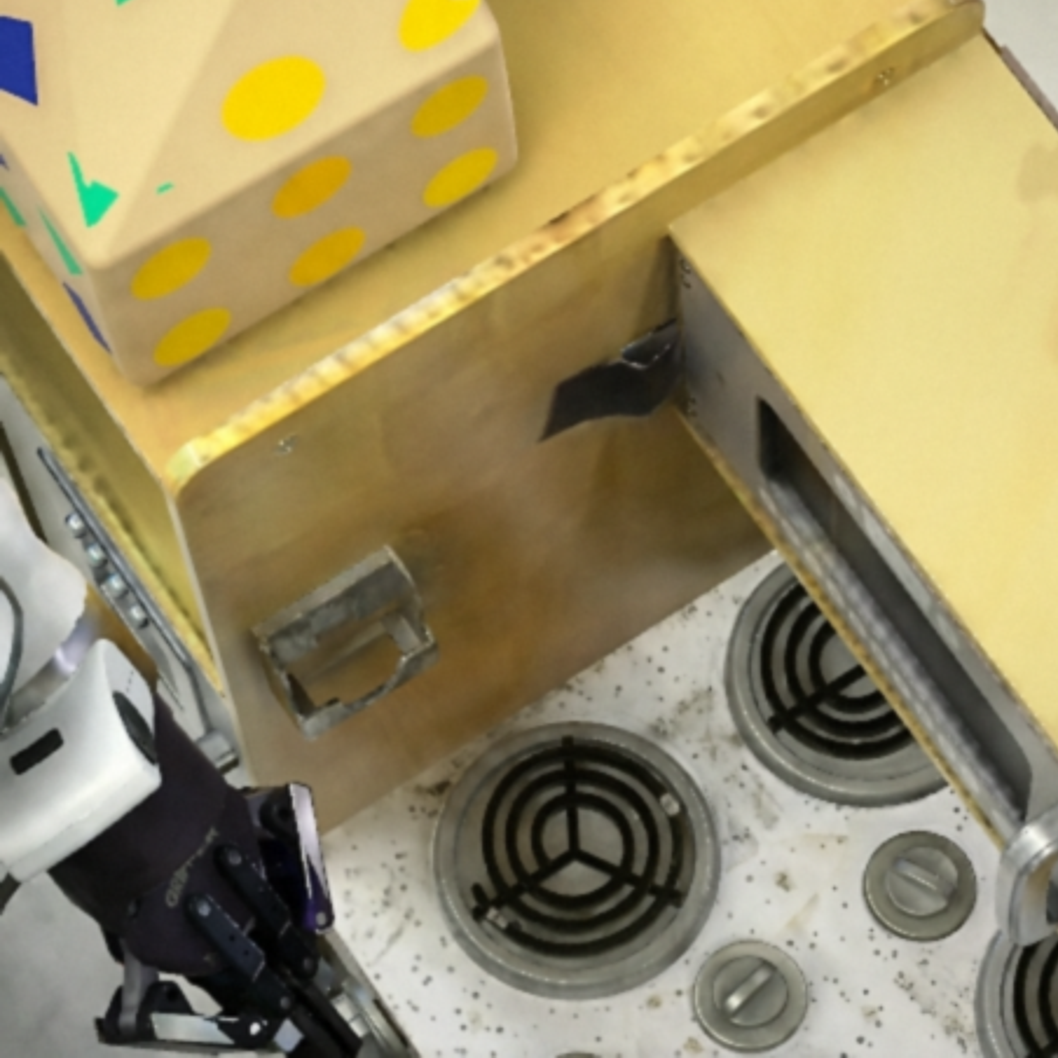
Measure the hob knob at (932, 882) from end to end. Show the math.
Physical size ≈ 3.5 cm
Endpoints: (884, 882), (959, 882)
Apparent size = 959 − 884 = 75 px
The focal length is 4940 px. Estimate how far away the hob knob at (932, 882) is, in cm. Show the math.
Depth = focal length × physical size / apparent size = 4940 × 3.5 / 75 = 230.5 cm
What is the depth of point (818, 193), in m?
1.98
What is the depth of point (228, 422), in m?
1.91
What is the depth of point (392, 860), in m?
2.32
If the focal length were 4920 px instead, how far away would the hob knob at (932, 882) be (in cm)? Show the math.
Depth = focal length × physical size / apparent size = 4920 × 3.5 / 75 = 229.6 cm
